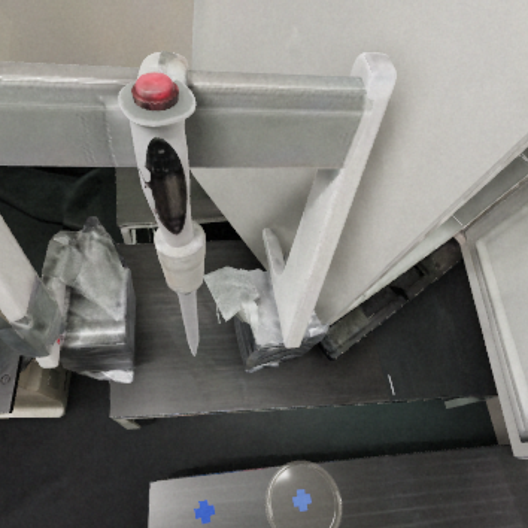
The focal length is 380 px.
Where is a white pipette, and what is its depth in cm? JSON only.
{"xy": [155, 87], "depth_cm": 17.7}
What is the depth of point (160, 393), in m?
0.501
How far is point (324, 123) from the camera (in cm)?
23.2
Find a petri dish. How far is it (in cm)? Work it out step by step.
Pixel: (302, 494)
Edges: (265, 506), (343, 506)
Apparent span = 343 - 265 = 78 px
True span ≈ 9.3 cm
Depth = focal length · true span / apparent span = 380 · 9.3 / 78 = 45.3 cm
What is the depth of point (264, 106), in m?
0.220
